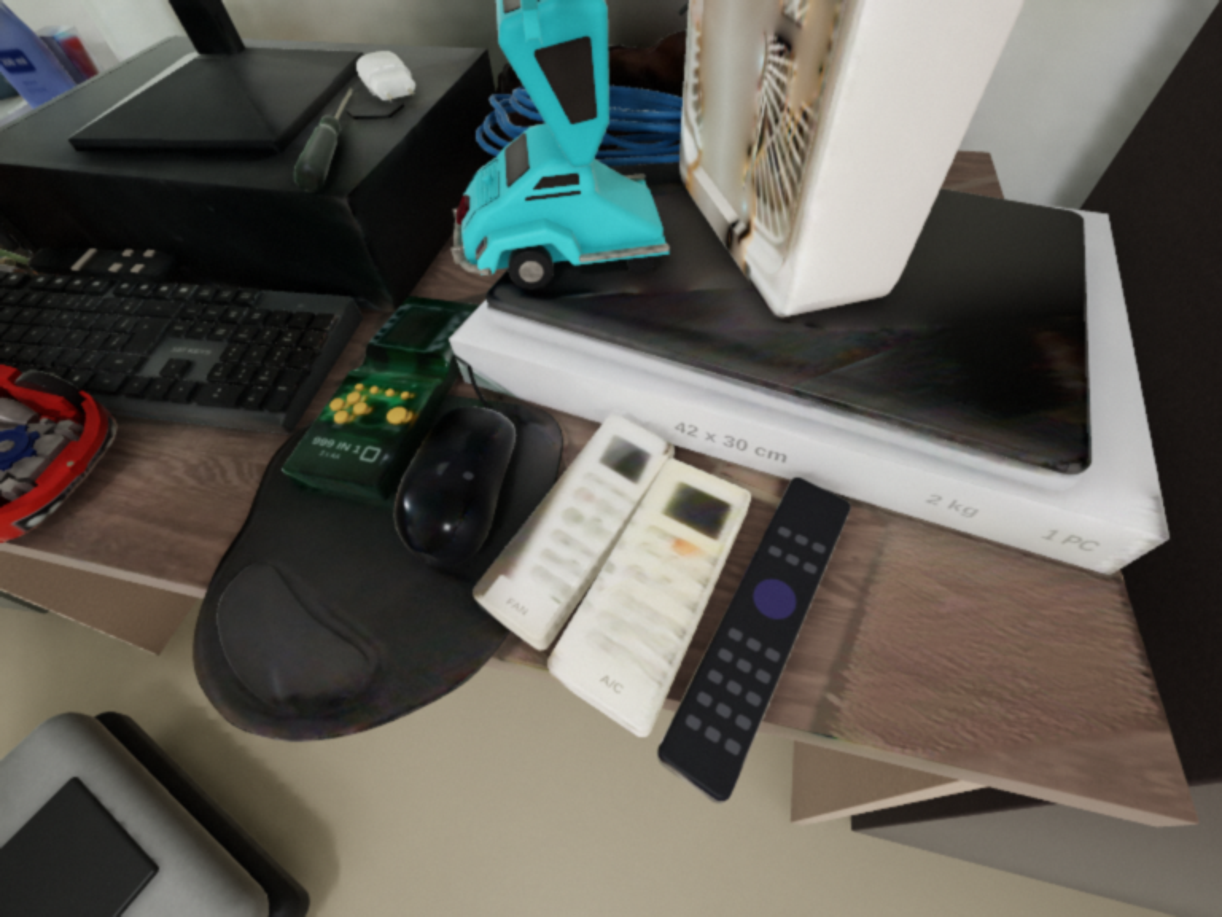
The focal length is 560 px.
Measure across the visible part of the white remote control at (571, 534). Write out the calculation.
Actual size: about 14.8 cm
Opposite edges: (505, 625), (648, 430)
Apparent size = sqrt((648 - 505)^2 + (625 - 430)^2) = 242 px
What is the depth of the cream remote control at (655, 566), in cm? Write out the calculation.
Actual size: about 14.6 cm
Opposite edges: (594, 706), (698, 469)
Apparent size = sqrt((698 - 594)^2 + (706 - 469)^2) = 259 px
Distance from the camera = focal length * actual size / apparent size = 560 * 14.6 / 259 = 31.6 cm
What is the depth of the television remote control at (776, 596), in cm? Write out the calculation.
Actual size: about 17.5 cm
Opposite edges: (688, 784), (827, 491)
Apparent size = sqrt((827 - 688)^2 + (784 - 491)^2) = 324 px
Distance from the camera = focal length * actual size / apparent size = 560 * 17.5 / 324 = 30.2 cm
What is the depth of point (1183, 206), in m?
0.401
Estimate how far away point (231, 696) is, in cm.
29.2
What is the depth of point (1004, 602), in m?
0.305
